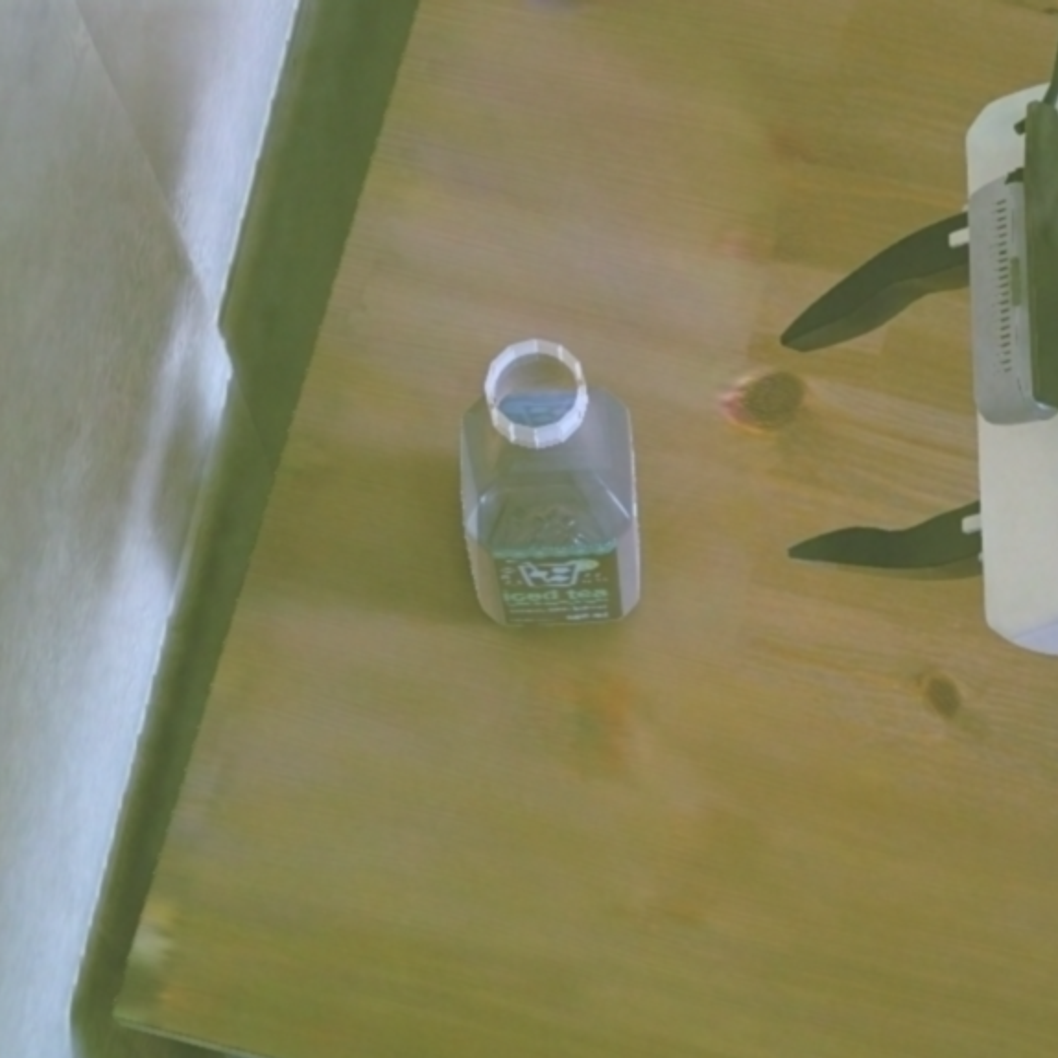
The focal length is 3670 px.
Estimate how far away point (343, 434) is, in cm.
151.2
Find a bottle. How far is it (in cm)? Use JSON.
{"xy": [529, 441], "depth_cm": 131.7}
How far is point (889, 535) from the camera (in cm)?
131.4
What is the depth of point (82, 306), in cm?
128.5
